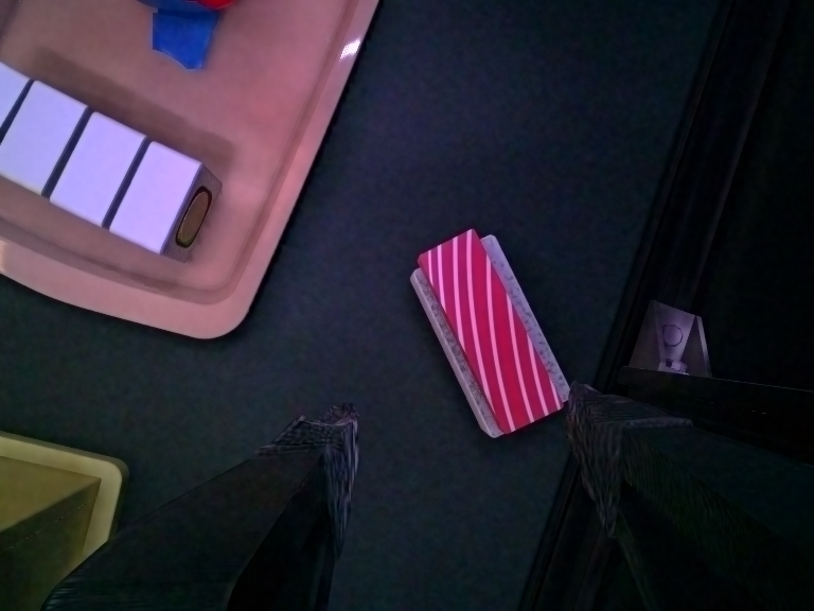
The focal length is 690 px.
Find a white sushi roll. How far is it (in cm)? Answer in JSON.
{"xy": [174, 207], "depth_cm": 24.8}
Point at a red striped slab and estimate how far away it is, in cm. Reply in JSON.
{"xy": [511, 380], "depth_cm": 25.7}
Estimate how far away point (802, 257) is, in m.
0.218
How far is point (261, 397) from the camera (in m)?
0.285
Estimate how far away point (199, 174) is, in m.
0.251
